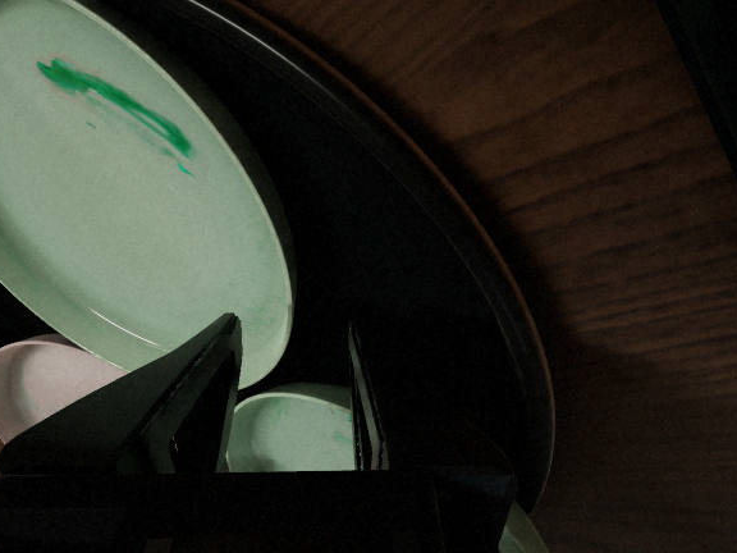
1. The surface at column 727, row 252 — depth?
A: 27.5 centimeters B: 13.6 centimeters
B
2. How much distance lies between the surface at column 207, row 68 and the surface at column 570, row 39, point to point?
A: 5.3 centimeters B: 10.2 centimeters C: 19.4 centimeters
B
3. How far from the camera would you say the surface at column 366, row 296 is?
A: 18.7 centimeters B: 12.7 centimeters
A
